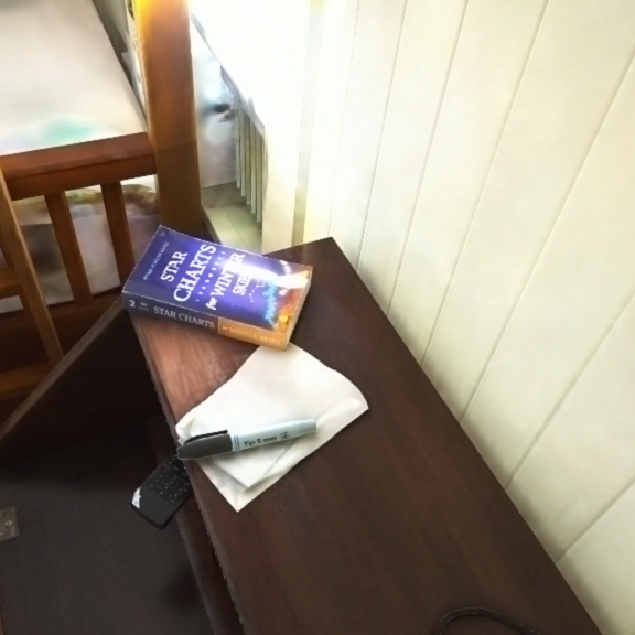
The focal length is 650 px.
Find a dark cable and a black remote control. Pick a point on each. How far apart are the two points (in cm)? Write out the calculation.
Dark cable: pixel (465, 610), depth ≈ 54.5 cm
Black remote control: pixel (161, 484), depth ≈ 70.8 cm
Difference across the image ≈ 29.4 cm
Depth difference = 70.8 - 54.5 = 16.3 cm
Straight-line distance = √(difference across the image² + depth difference²) = √(29.4² + 16.3²) = 33.6 cm
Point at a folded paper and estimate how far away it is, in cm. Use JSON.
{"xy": [240, 406], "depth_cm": 66.6}
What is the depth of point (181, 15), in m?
1.022
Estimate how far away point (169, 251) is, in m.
0.763
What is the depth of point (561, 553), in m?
0.613
